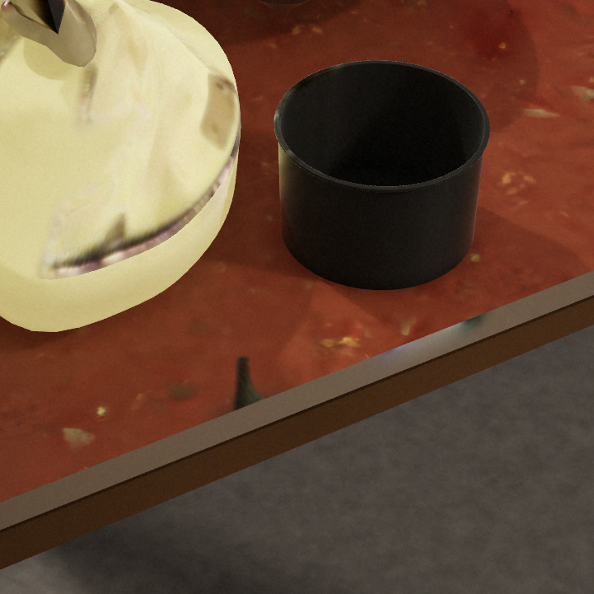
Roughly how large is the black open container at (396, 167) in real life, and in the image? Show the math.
Actual span ≈ 10.4 cm
Opposite edges: (279, 175), (480, 175)
Span in pixels = 480 - 279 = 201 px
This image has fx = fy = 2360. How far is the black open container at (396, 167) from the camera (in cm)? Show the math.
Distance from the camera = focal length * actual span / span in pixels = 2360 * 10.4 / 201 = 122.1 cm
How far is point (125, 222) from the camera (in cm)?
116.6
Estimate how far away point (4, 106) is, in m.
1.198
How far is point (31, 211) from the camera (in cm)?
116.2
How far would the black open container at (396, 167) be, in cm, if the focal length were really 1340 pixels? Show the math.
Distance from the camera = focal length * actual span / span in pixels = 1340 * 10.4 / 201 = 69.3 cm
